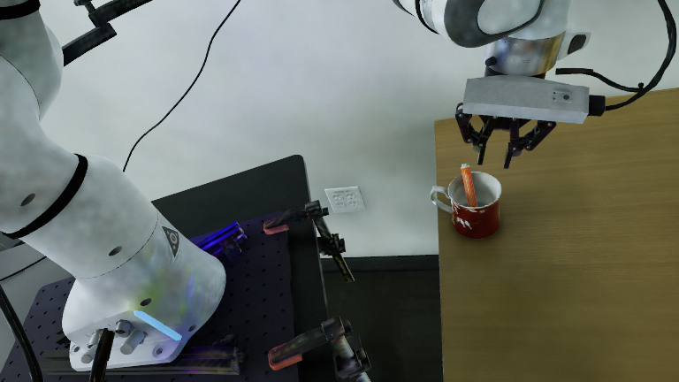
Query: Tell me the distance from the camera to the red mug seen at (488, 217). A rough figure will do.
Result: 70 cm
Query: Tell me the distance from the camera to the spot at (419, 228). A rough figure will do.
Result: 138 cm
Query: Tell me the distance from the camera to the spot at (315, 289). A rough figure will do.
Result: 55 cm
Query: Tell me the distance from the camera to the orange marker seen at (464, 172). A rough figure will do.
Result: 73 cm
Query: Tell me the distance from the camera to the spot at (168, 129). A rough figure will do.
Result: 120 cm
